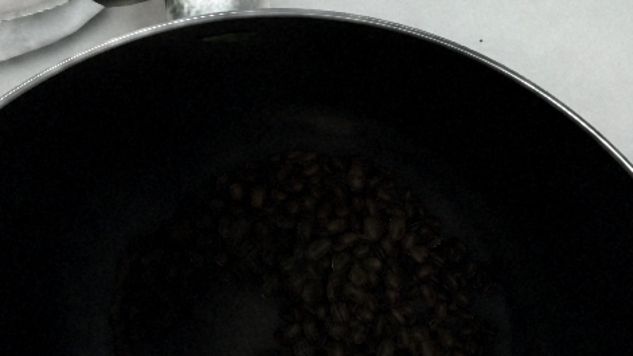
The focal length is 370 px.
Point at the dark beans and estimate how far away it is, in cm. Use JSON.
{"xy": [335, 335], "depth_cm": 18.5}
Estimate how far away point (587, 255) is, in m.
0.136
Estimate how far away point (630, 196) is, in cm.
10.1
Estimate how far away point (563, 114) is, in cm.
9.7
